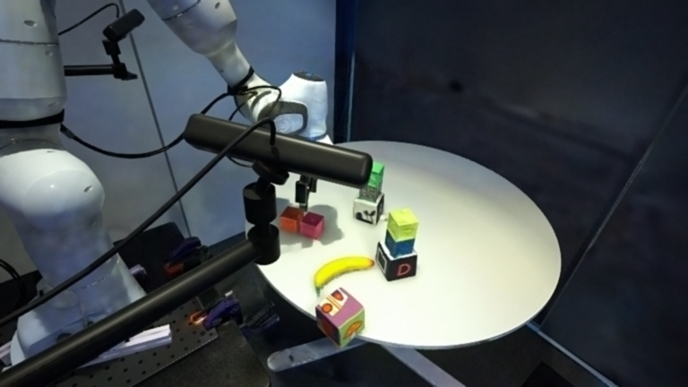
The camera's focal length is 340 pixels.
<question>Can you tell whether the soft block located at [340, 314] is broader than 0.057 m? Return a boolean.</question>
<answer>True</answer>
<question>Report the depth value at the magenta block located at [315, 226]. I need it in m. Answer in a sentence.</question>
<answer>That's 0.974 m.</answer>
